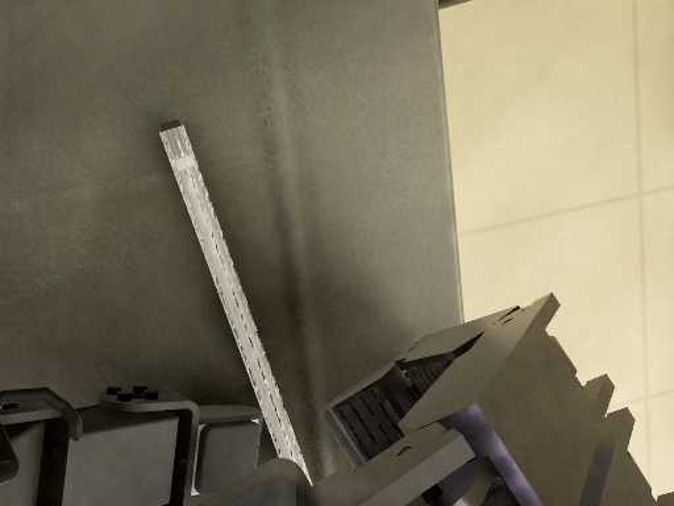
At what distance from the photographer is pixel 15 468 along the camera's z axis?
0.408 feet

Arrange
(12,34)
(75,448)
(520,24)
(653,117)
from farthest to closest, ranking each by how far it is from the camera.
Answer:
(653,117) → (520,24) → (12,34) → (75,448)

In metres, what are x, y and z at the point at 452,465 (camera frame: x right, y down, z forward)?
(0.016, 0.029, 0.089)

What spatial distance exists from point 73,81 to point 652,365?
1.056 metres

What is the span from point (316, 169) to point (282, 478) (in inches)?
4.19

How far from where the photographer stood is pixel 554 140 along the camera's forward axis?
36.71 inches

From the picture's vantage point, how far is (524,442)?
104mm

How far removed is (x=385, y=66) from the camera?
0.188m

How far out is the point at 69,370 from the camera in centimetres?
19.0

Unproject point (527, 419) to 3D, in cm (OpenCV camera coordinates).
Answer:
(3.2, 2.8, 10.8)

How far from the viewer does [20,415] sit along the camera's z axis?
137 millimetres

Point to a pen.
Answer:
(223, 273)

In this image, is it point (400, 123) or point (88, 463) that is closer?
point (88, 463)

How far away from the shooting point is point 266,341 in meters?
0.198

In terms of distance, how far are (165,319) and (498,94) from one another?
0.801 m

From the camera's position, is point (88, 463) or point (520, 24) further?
point (520, 24)

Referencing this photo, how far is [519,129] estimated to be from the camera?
920 millimetres

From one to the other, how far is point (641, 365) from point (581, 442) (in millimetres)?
1023
